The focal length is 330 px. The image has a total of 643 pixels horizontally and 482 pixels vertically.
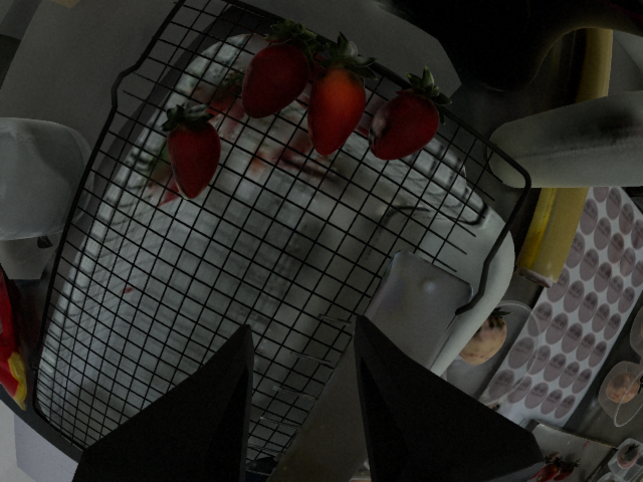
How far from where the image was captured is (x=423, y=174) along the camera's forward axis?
188 mm

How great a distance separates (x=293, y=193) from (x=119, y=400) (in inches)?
11.05

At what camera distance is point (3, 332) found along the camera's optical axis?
0.219 meters

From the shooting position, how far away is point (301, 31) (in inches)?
5.63

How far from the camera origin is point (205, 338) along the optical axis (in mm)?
263

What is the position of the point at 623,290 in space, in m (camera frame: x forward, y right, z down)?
(0.293, 0.396, 0.065)

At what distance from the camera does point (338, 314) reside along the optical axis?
0.266 meters

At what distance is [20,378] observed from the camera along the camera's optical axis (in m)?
0.227

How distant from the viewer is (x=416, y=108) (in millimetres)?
152

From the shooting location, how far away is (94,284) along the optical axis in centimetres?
19.8

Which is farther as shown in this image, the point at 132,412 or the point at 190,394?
the point at 132,412

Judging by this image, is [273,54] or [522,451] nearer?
[522,451]

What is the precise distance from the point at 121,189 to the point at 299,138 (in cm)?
13.7

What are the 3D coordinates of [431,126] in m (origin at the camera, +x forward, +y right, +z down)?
(0.156, 0.057, -0.060)

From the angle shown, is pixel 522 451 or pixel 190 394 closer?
pixel 522 451

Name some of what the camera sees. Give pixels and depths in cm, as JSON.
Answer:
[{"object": "strawberries", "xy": [275, 68], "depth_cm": 14.4}, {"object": "black wire rack", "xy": [487, 144], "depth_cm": 17.2}]

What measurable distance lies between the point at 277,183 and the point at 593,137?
0.731ft

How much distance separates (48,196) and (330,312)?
0.247 meters
